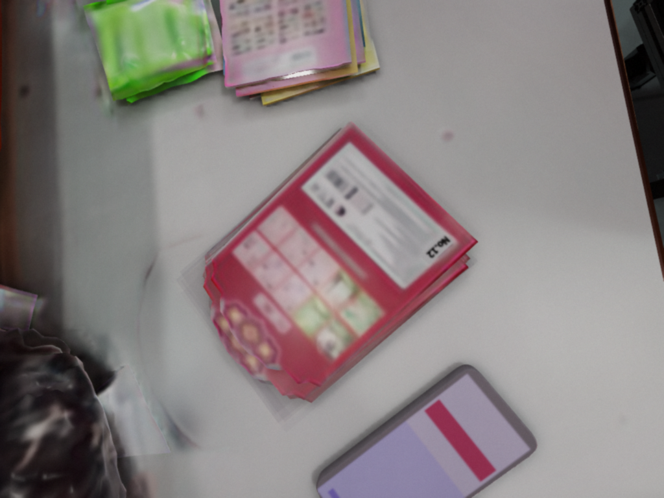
### Between the phone at (474,441) and the green packet at (156,37), which is further from where the shot was taken?
The green packet

### Camera distance of point (137,10)?
10.5 inches

### In this picture, how far from the camera is the red card packet at (259,285)?
9.4 inches

### is point (454,263) further away than 5.1 inches from cam
Answer yes or no.
Yes

